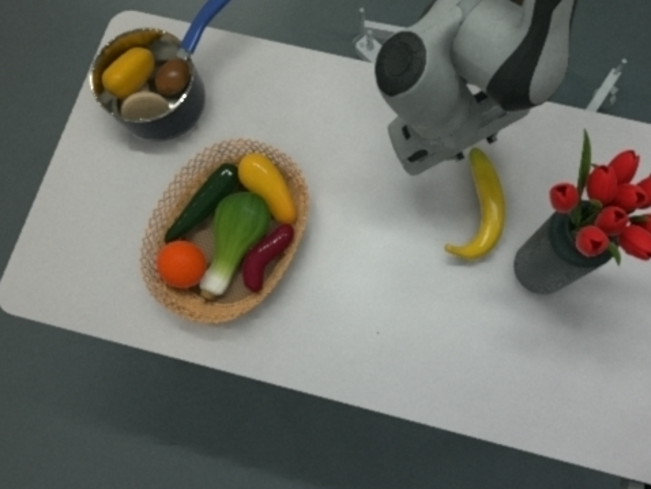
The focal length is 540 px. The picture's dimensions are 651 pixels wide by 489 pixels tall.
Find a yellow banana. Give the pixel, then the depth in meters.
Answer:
[490, 237], 0.852 meters

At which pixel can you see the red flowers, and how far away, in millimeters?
(610,183), 582 millimeters

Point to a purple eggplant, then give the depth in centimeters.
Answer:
(266, 254), 87.7 centimeters

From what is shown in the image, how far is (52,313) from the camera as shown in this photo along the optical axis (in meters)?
0.925

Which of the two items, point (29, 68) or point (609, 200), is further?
point (29, 68)

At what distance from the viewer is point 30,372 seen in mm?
1676

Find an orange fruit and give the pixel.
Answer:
(192, 264)

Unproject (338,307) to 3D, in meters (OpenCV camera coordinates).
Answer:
(0.022, 0.103, 0.882)

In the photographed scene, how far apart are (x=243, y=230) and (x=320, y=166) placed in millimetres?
185

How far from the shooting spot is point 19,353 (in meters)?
1.696

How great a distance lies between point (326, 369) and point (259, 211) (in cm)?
27.2

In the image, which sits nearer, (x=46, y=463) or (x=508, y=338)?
(x=508, y=338)

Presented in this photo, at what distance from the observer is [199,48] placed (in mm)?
1037

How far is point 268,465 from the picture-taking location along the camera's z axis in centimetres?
153.4

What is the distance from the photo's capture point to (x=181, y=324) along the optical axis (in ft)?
2.949

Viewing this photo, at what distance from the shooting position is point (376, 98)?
0.977 meters

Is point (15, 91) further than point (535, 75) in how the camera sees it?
Yes

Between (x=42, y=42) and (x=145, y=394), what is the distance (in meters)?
1.259

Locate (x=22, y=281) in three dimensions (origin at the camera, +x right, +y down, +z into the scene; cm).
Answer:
(-50.2, 6.4, 94.5)

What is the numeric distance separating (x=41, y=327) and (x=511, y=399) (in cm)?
145.8

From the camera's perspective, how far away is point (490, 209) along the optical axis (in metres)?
0.861

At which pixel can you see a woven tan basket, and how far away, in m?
[194,304], 0.890 m
